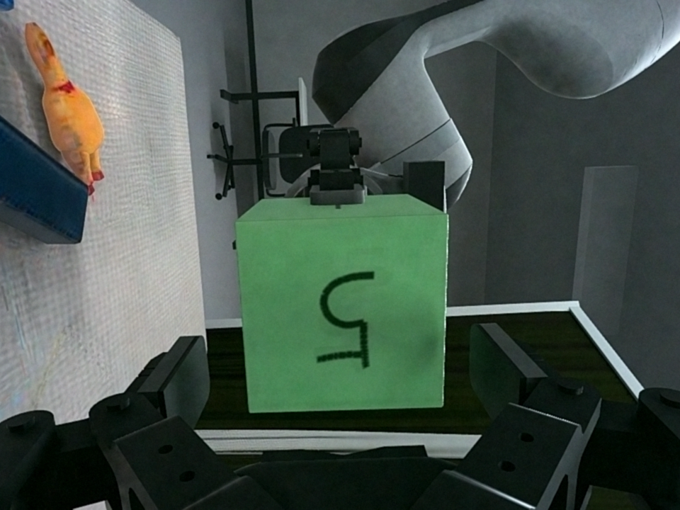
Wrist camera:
Which sits further from the lens, the orange rubber chicken @ 79,131 or the green numbered cube @ 321,292?
=> The orange rubber chicken
Which sits further from the lens, the spot at 401,411 or the spot at 359,72?
=> The spot at 401,411
Which sits further from the lens, the spot at 204,397 or the spot at 569,401?
=> The spot at 204,397
